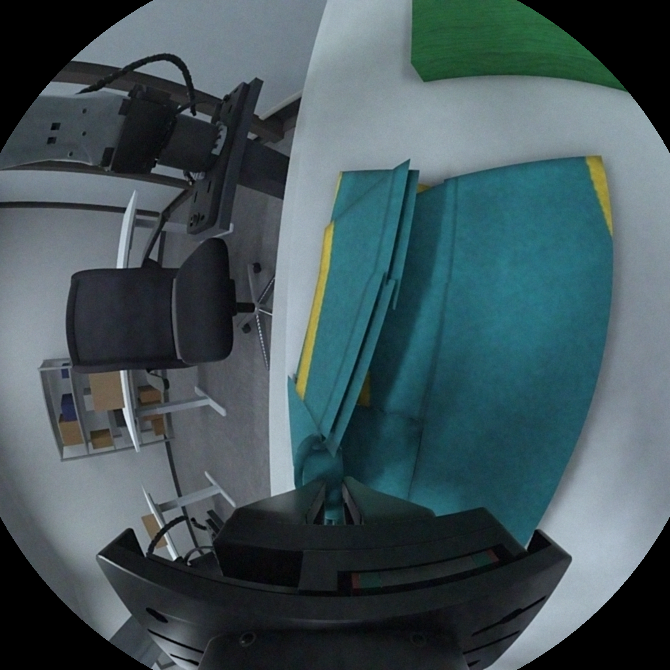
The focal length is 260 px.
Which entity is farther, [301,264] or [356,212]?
[301,264]

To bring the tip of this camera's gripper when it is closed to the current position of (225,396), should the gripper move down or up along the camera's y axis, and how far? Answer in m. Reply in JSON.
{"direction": "down", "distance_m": 0.394}

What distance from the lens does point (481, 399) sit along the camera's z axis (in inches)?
3.99

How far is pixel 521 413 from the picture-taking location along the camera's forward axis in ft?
0.29

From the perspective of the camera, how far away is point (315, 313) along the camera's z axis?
5.77 inches

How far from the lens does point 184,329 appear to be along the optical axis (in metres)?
1.00

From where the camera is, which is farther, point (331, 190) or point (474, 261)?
point (331, 190)

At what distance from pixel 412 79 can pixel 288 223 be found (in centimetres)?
14.8

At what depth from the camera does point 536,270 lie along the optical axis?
0.08 meters

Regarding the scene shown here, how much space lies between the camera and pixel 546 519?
81 mm

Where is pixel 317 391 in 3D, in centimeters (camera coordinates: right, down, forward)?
(-0.9, 2.8, 12.7)

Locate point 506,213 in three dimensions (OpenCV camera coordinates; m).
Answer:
(0.074, -0.053, 0.088)

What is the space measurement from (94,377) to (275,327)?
184.4 cm

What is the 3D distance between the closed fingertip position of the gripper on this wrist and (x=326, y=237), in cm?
13.9

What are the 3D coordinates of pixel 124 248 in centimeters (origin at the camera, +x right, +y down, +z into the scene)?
(-116.8, -47.8, 107.6)

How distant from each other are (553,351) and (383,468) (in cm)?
11.1

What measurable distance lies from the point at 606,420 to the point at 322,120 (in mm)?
266

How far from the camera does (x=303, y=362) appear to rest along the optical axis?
0.15 metres

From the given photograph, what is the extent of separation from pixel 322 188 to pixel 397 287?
11.4cm

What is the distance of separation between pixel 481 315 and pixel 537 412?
50 millimetres

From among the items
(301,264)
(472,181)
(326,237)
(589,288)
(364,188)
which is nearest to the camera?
(589,288)

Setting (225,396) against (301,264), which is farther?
(225,396)

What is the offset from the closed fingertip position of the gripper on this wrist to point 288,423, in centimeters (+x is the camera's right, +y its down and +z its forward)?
(-3.7, -1.0, 7.6)

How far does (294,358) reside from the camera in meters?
0.19

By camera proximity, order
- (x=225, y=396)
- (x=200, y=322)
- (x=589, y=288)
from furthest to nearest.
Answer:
1. (x=225, y=396)
2. (x=200, y=322)
3. (x=589, y=288)

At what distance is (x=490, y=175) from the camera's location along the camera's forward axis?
0.09 m

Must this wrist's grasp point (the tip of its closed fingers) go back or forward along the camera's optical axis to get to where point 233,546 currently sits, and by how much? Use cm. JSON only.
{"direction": "back", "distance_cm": 8.1}
